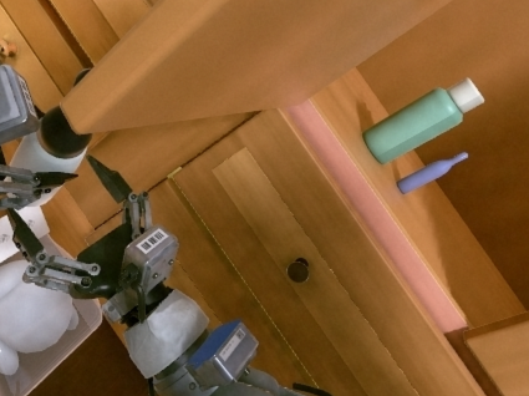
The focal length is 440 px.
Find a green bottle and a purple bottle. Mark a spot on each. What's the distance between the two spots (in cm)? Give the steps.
Green bottle: at (426, 115), depth ≈ 64.2 cm
Purple bottle: at (431, 169), depth ≈ 67.7 cm
Gap in the image plane ≈ 8.5 cm
Depth gap = 67.7 - 64.2 = 3.5 cm
Total distance = sqrt(gap in the image plane^2 + depth gap^2) = sqrt(8.5^2 + 3.5^2) = 9.2 cm
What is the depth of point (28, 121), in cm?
27.4
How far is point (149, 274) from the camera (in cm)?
35.4
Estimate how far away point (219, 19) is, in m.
0.183
